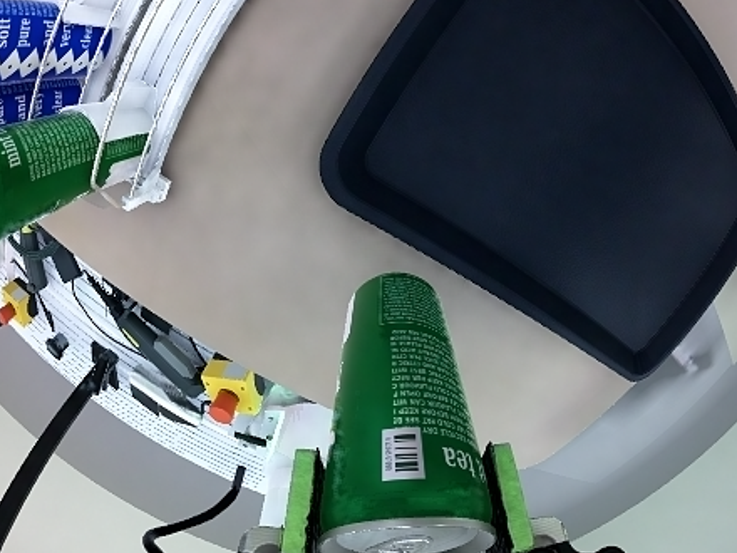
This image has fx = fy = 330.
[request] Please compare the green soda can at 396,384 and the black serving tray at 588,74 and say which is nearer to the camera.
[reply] the green soda can
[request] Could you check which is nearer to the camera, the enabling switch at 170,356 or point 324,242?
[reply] point 324,242
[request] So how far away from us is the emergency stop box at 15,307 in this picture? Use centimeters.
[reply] about 41.6 cm
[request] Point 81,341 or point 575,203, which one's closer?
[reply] point 575,203
